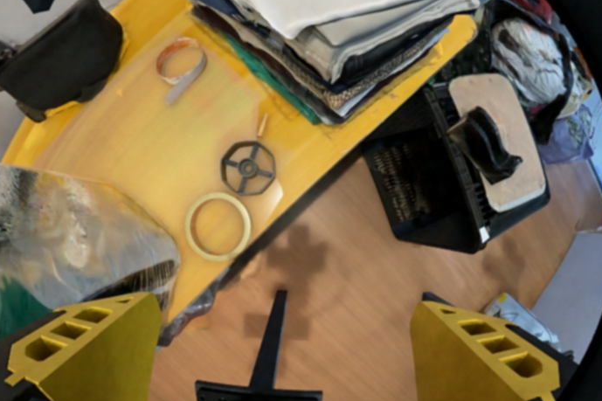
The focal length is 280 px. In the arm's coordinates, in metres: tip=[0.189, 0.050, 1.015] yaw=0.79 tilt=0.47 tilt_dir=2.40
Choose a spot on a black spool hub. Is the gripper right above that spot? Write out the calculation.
Black spool hub: pixel (224, 161)
Spot straight below the gripper: (297, 224)
Offset right in the image ≈ -0.097 m
Offset up in the image ≈ 0.104 m
Image right, in the arm's axes = (cos(yaw), sin(yaw)) = (cos(0.79), sin(0.79)) = (0.704, 0.710)
Image up, in the arm's axes = (-sin(yaw), cos(yaw)) = (-0.710, 0.704)
Move = offset right * image right + offset up * image up = -0.097 * (0.704, 0.710) + 0.104 * (-0.710, 0.704) = (-0.142, 0.004) m
New position = tip + move = (0.189, 0.050) + (-0.142, 0.004) = (0.047, 0.054) m
Distance to move = sqrt((-0.142)^2 + 0.004^2) = 0.142 m
Lined up (within 0.02 m)? 0.142 >= 0.02, so no
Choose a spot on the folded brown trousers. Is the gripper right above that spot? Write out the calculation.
Folded brown trousers: pixel (324, 107)
Spot straight below the gripper: (297, 224)
Offset right in the image ≈ 0.033 m
Offset up in the image ≈ 0.169 m
Image right, in the arm's axes = (cos(yaw), sin(yaw)) = (cos(0.79), sin(0.79)) = (0.704, 0.710)
Image up, in the arm's axes = (-sin(yaw), cos(yaw)) = (-0.710, 0.704)
Move = offset right * image right + offset up * image up = 0.033 * (0.704, 0.710) + 0.169 * (-0.710, 0.704) = (-0.097, 0.142) m
New position = tip + move = (0.189, 0.050) + (-0.097, 0.142) = (0.092, 0.192) m
Distance to move = sqrt((-0.097)^2 + 0.142^2) = 0.172 m
Lined up (within 0.02 m)? 0.172 >= 0.02, so no
